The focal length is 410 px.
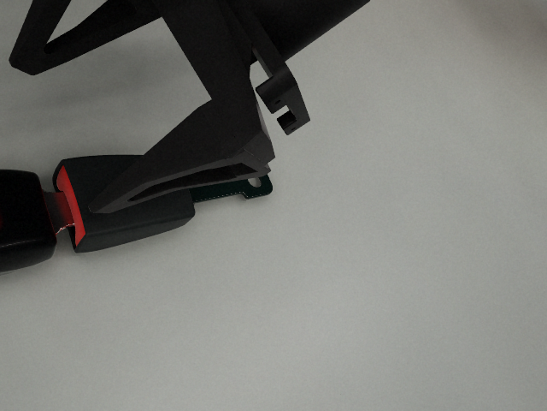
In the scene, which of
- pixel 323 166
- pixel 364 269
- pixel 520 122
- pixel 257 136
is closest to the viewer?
pixel 257 136

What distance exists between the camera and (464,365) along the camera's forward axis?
14.83 inches

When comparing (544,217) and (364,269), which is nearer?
(364,269)

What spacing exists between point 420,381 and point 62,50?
345 millimetres

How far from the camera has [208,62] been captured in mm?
141

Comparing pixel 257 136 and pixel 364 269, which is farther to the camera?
pixel 364 269

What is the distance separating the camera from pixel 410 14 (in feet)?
2.220

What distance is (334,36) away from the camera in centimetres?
51.0

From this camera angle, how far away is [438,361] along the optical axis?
1.182ft

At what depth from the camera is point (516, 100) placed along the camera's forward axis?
0.774 meters

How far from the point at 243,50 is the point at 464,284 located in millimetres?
385

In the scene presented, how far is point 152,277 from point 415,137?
1.252ft

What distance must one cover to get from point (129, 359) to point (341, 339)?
15.9cm

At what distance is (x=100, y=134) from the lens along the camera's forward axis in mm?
281

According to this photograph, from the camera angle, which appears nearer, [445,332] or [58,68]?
[58,68]

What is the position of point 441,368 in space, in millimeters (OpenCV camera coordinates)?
(148, 143, 359)

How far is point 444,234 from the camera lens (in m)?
0.451

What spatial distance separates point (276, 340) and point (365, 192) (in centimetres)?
18.7

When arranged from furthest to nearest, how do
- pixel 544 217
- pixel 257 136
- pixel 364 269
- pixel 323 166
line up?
pixel 544 217, pixel 323 166, pixel 364 269, pixel 257 136

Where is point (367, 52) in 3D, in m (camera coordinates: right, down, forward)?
(0.123, -0.201, 0.537)

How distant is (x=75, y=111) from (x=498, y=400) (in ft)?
1.432

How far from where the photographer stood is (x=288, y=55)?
0.173m

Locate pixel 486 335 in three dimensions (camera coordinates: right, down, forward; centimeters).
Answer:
(21.7, 13.2, 41.4)
